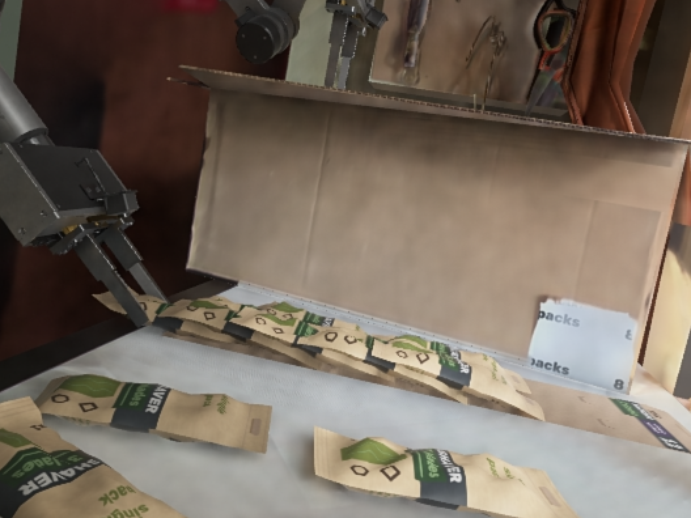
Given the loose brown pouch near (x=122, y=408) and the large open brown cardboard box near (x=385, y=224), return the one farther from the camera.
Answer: large open brown cardboard box
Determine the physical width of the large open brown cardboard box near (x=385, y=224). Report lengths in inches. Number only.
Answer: 10.4
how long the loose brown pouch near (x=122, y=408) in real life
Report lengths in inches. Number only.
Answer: 5.8
